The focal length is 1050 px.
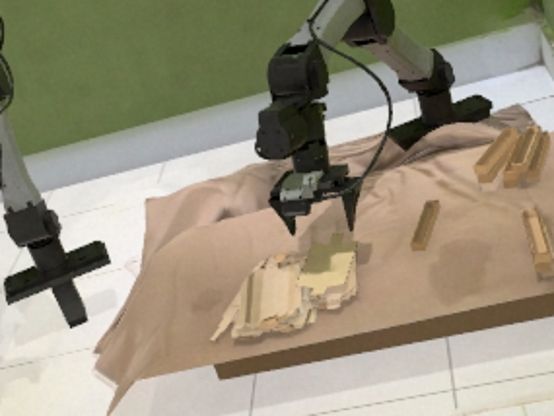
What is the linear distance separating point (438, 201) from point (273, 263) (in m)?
0.295

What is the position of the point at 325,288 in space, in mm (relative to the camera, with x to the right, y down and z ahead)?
(75, 123, 1613)

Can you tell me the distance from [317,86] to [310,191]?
0.513 feet

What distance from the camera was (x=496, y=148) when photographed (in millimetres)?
1854

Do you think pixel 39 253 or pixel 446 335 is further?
pixel 39 253

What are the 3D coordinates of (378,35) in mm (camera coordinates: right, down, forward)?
(166, -284, 1790)

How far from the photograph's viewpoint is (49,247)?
1.931 m

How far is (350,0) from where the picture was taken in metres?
1.718

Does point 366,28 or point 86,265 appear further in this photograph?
point 86,265

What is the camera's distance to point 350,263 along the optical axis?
165.8 cm

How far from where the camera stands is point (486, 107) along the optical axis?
6.804ft

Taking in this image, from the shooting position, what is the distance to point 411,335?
1.651 metres

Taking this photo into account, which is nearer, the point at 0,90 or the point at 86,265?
the point at 0,90

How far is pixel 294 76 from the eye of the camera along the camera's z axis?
1587 mm

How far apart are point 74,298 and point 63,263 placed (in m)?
0.080

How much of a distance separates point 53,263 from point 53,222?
0.089 m

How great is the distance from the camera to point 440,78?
2008 mm
